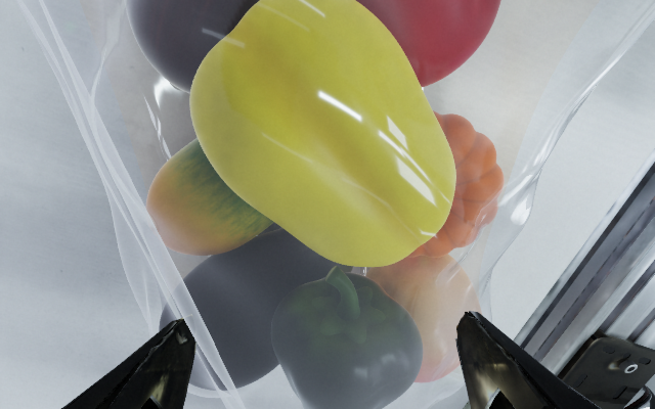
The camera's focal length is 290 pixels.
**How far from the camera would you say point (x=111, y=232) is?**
20.8 cm.

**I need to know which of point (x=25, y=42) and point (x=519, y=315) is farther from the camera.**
Point (x=519, y=315).

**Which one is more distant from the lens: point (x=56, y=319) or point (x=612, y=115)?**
Point (x=56, y=319).

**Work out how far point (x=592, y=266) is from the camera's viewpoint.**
24.3 cm.

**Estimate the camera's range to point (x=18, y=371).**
24.9 cm.

